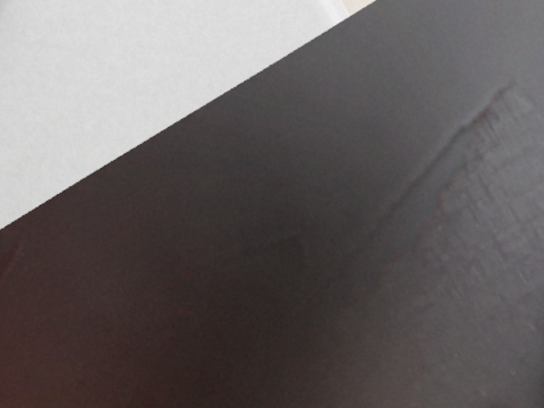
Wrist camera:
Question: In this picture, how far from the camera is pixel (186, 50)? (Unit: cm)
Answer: about 64.4 centimeters

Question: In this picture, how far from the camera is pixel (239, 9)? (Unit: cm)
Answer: about 63.9 centimeters

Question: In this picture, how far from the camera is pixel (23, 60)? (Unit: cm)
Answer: about 64.7 centimeters

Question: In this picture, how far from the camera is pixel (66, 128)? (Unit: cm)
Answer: about 65.3 centimeters

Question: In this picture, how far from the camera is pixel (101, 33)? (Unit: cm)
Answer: about 64.3 centimeters

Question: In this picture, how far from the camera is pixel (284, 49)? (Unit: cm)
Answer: about 64.2 centimeters

